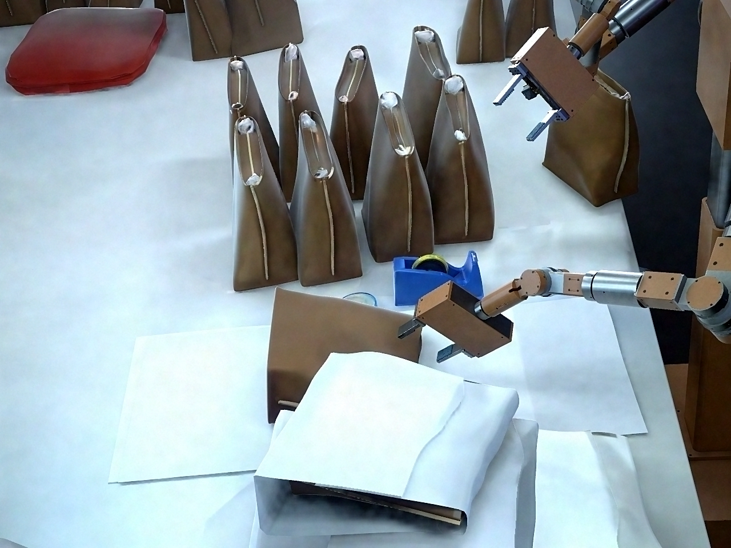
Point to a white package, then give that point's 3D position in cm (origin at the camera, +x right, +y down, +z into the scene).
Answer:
(372, 432), at (1.0, 23.2, 165.6)

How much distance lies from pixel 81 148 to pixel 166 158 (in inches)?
11.19

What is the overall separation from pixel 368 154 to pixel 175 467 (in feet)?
3.283

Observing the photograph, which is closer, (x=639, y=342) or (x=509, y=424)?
(x=509, y=424)

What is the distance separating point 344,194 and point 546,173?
2.167 feet

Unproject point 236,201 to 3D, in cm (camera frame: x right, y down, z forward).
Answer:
(-28.8, -16.3, 253.1)

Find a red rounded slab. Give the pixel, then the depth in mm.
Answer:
(67, 64), 3614 mm

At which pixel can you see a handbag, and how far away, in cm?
(488, 48), 344.3 cm

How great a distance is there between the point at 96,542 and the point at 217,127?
62.65 inches

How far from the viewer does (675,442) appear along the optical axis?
204.8 cm

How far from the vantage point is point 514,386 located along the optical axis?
7.238ft

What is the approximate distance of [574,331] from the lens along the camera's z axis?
91.76 inches

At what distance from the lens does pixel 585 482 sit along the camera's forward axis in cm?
185.2

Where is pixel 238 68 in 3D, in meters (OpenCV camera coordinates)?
(-0.330, -0.535, 2.943)

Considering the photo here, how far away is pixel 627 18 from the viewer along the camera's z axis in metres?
2.467

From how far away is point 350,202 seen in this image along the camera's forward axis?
8.582ft

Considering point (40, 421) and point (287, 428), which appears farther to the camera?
point (40, 421)

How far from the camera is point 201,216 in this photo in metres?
2.880

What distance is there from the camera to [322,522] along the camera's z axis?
1.653m

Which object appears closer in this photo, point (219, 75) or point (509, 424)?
point (509, 424)
